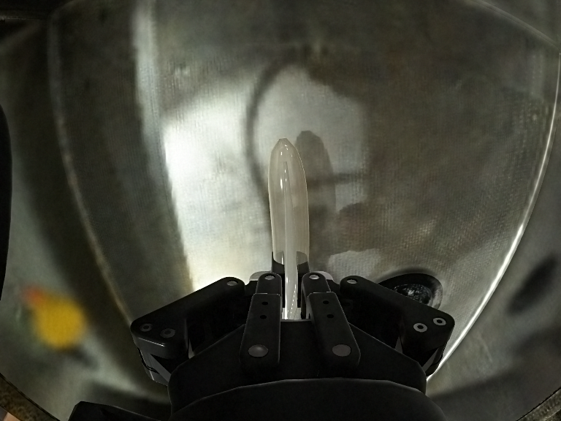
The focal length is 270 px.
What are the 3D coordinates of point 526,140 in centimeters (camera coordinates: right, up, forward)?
(19.5, 5.5, 14.4)

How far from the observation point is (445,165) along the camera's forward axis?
159mm

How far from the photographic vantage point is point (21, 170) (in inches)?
4.29

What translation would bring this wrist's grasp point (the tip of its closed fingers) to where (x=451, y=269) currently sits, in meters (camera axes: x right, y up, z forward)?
(0.152, -0.018, 0.031)

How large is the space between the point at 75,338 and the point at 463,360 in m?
0.407

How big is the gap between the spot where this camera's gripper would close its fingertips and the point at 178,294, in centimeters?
11.1

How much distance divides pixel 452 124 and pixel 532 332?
0.201 metres

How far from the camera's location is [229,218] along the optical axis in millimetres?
181

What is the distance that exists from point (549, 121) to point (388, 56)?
0.528 ft

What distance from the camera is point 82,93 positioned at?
0.436ft

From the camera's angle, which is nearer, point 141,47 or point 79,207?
point 141,47

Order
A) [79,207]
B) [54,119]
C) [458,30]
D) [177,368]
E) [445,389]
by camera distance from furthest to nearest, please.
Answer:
[445,389]
[79,207]
[54,119]
[458,30]
[177,368]

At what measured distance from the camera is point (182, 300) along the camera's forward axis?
0.346 feet

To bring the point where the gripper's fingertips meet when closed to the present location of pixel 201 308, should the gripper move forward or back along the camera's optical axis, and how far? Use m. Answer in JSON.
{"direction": "back", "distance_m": 0.072}

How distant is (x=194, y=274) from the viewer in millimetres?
205

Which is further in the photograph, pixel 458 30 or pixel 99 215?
pixel 99 215

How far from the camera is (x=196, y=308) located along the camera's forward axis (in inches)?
4.03

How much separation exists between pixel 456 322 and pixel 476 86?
0.251m

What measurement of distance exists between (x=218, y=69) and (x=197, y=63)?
1.3 centimetres

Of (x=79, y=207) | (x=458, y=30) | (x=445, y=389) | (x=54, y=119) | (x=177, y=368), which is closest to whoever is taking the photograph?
(x=177, y=368)

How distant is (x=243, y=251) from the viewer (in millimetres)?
194

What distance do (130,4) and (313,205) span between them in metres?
0.177

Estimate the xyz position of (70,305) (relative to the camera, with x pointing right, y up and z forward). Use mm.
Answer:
(-161, -73, 152)

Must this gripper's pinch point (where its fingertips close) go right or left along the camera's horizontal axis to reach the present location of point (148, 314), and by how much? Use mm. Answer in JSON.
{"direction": "left", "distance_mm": 59}

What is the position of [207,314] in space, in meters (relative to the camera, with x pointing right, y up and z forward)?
(-0.032, -0.045, 0.107)

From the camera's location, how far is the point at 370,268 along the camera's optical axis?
20.5 cm
